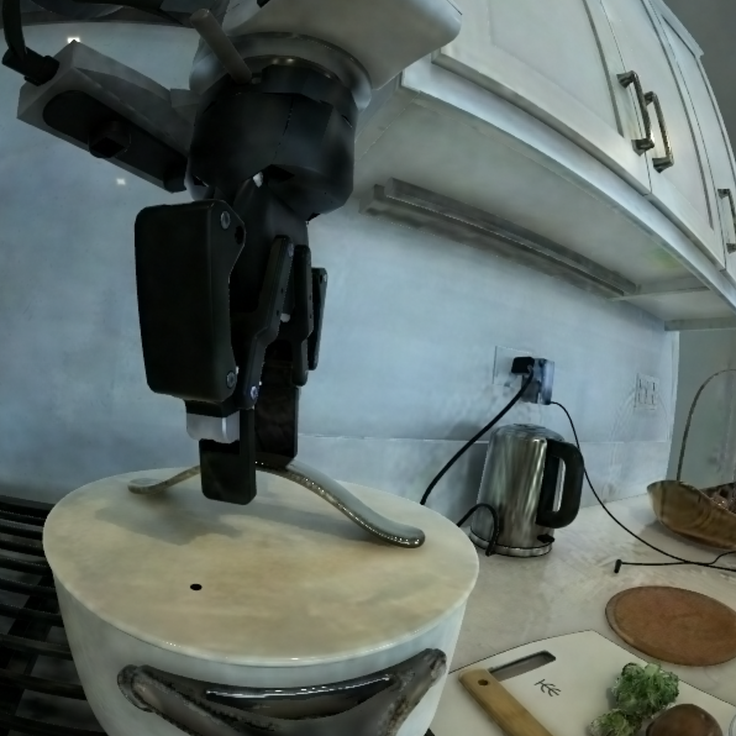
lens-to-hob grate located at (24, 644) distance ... 0.138 m.
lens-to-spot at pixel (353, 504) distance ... 0.170 m.
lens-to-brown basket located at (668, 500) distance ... 0.587 m.
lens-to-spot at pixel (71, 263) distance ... 0.409 m.
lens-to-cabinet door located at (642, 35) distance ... 0.506 m.
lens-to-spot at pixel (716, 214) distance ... 0.544 m.
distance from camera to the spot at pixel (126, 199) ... 0.435 m.
